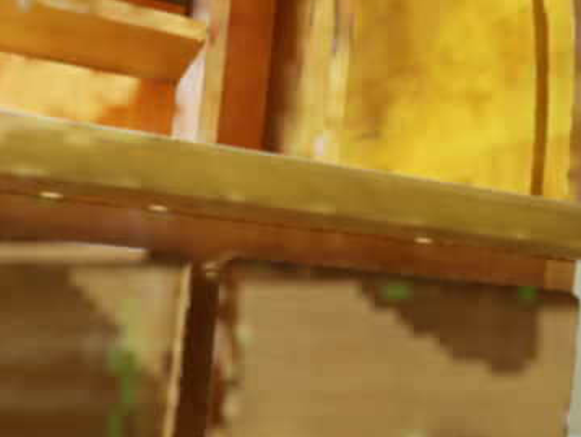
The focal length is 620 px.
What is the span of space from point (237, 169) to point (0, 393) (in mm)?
106

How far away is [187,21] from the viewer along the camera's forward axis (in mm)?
578

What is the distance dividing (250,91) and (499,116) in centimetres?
47.7

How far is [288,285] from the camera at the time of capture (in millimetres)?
233

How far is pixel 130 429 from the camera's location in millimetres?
213

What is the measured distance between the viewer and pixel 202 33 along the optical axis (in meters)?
0.582

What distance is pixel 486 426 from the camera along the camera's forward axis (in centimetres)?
26.1

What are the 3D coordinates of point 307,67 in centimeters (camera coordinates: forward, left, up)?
(62.4, -1.7, 14.8)

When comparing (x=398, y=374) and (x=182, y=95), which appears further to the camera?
(x=182, y=95)

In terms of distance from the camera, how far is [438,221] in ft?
0.781

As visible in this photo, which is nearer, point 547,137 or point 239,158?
point 239,158

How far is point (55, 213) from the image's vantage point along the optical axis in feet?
0.746

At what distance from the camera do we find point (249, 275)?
9.01 inches

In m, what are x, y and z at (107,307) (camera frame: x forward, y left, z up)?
(0.212, 0.062, -0.031)

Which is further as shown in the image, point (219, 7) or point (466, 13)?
point (219, 7)

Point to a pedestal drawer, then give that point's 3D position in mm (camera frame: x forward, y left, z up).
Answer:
[330, 436], at (237, -15, -85)

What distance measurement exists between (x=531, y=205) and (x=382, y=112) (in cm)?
24.4

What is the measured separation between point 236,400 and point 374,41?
0.368 m
